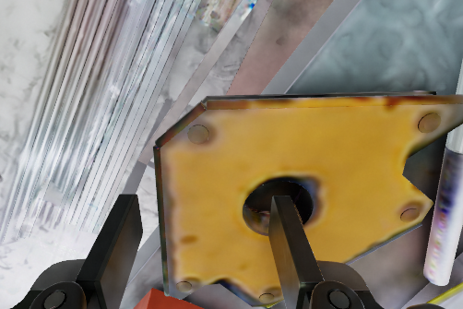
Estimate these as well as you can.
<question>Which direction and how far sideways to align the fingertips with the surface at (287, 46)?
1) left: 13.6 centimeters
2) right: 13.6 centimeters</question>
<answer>2) right: 13.6 centimeters</answer>
